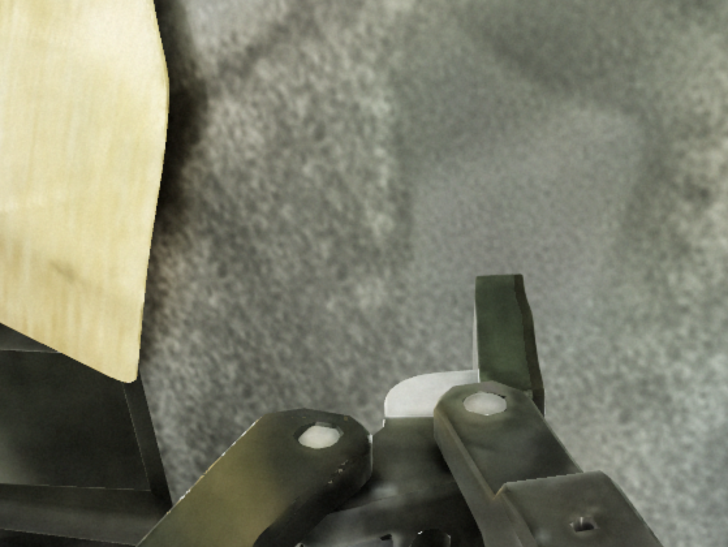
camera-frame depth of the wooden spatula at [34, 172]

~26.3 cm.

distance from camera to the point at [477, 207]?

~23.0 cm.

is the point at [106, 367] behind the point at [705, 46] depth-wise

Yes.

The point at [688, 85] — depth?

~20.4 cm.

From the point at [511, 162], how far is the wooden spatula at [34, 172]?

~10.8 cm.

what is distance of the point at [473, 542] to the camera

~12.4 cm.

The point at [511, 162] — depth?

~22.4 cm.

